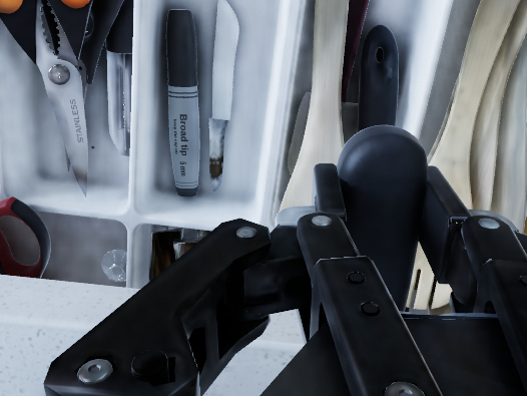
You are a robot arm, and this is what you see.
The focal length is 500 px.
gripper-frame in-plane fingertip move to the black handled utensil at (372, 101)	right 3.1 cm / down 2.0 cm
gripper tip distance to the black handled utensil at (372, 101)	18.8 cm
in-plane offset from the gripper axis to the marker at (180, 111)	left 10.6 cm / down 3.1 cm
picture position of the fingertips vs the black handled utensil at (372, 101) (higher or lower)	lower
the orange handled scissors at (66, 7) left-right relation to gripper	left
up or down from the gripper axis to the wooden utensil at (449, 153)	down
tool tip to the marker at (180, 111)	22.4 cm
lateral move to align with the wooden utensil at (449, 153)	right 8.3 cm
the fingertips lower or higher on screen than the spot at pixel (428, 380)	higher
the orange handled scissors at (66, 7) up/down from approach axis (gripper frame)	up 4.5 cm
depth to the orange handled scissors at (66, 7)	30.6 cm
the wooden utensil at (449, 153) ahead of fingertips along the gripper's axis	16.6 cm
